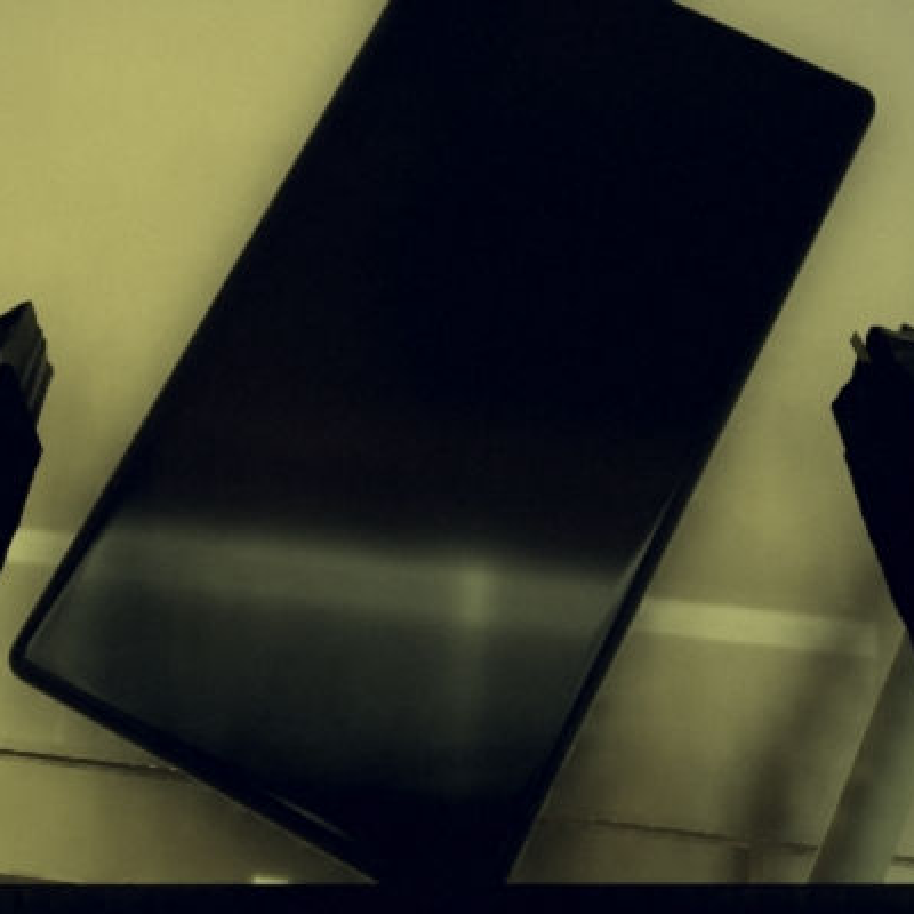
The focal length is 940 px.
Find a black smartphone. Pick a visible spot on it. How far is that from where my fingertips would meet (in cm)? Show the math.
Where the fingertips would meet: pixel (434, 340), depth ≈ 12.2 cm
Black smartphone: pixel (515, 199), depth ≈ 14.1 cm
Forward = object depth − fingertip depth = 14.1 − 12.2 = 1.9 cm
Right of the fingertips ≈ 1.3 cm
Down from the fingertips ≈ -2.3 cm
Total distance = √(forward² + right² + down²) = √(1.9² + 1.3² + (-2.3)²) = 3.3 cm
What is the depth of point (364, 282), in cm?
13.9
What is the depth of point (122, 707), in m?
0.13
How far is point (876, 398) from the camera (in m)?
0.11
